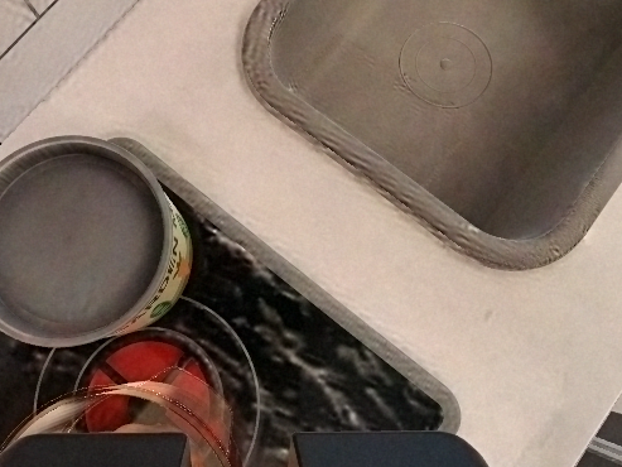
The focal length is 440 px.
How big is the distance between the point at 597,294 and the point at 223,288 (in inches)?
6.33

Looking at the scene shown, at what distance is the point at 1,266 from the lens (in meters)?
0.129

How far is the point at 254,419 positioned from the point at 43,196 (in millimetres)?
117

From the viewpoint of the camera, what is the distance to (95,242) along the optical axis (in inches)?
5.30

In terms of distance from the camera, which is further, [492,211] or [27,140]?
[492,211]

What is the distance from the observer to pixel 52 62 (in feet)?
0.590

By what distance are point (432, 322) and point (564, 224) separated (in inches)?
2.83

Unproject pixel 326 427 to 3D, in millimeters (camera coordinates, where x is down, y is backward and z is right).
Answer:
(78, -181, 5)

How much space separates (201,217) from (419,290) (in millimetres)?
100

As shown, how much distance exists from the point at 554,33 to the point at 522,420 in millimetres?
247

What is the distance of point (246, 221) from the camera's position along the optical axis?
19.4 centimetres

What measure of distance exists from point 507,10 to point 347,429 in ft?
0.930

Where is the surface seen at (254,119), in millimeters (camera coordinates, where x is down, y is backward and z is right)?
(-53, -203, -27)

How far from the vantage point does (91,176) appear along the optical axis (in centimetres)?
13.8

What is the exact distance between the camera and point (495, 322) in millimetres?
203

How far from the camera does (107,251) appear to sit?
0.135m

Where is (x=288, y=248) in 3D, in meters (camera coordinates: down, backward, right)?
(0.006, -0.195, -0.011)

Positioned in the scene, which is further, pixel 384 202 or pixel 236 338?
pixel 384 202

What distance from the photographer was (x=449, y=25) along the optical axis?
0.997 ft

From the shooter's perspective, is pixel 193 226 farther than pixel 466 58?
No

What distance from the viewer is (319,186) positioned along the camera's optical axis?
202 millimetres

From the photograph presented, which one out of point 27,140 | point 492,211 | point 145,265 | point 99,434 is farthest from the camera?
point 492,211

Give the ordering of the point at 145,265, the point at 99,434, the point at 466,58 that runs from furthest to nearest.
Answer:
the point at 466,58, the point at 145,265, the point at 99,434
